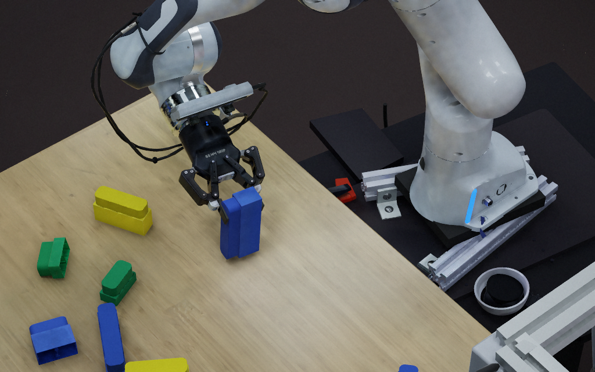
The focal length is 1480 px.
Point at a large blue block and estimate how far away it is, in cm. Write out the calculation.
Position in the image: (242, 207)
Opposite edges: (220, 222), (260, 223)
Size in the image = √((260 − 220)² + (223 − 222)²) = 40 px
Real size ≈ 6.5 cm
Distance = focal length × real size / size in the image = 1480 × 6.5 / 40 = 240.5 cm
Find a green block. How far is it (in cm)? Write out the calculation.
Position in the image: (119, 288)
Opposite edges: (103, 300), (131, 264)
Size in the image = √((131 − 103)² + (300 − 264)²) = 46 px
Real size ≈ 7.3 cm
Distance = focal length × real size / size in the image = 1480 × 7.3 / 46 = 234.9 cm
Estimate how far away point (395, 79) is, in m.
3.899
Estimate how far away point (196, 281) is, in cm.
241.2
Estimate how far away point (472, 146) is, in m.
2.384
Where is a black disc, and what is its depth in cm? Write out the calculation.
Position in the image: (500, 288)
Opposite edges: (481, 306), (525, 276)
Size in the image = √((525 − 481)² + (306 − 276)²) = 53 px
Real size ≈ 9.2 cm
Distance = focal length × real size / size in the image = 1480 × 9.2 / 53 = 256.9 cm
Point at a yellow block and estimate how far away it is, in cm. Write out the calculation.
Position in the image: (135, 217)
Opposite edges: (95, 201), (152, 220)
Size in the image = √((152 − 95)² + (220 − 201)²) = 60 px
Real size ≈ 10.0 cm
Distance = focal length × real size / size in the image = 1480 × 10.0 / 60 = 246.7 cm
